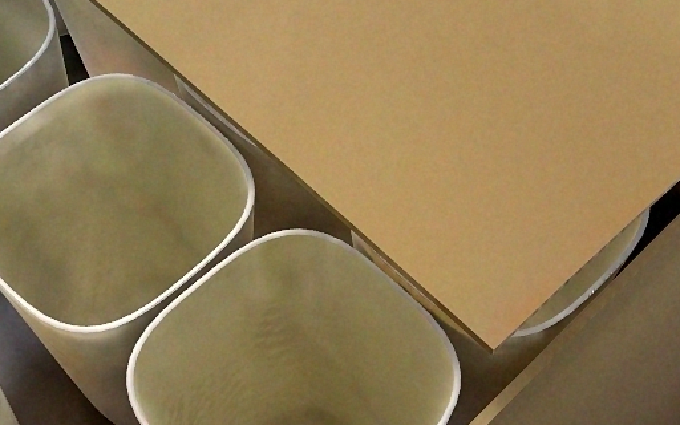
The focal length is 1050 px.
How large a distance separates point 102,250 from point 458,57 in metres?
0.222

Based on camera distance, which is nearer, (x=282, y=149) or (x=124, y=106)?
(x=282, y=149)

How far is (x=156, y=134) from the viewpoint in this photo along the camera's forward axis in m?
0.479

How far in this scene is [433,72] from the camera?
0.413 meters

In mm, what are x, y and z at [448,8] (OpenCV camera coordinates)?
(44, -83, 432)

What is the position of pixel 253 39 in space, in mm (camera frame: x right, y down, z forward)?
(-34, -69, 419)

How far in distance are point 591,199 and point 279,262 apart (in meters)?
0.126

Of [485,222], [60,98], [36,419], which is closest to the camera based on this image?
[485,222]

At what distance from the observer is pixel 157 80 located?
1.759 feet

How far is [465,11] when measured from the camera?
1.418 feet

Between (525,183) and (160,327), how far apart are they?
0.480ft

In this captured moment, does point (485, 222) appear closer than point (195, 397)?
Yes

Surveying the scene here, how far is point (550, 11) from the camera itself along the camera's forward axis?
0.437 m

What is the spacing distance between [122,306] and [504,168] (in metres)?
0.267

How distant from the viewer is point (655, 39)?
1.424 feet

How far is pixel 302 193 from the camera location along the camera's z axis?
1.497ft

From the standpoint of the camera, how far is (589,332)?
1.293 ft
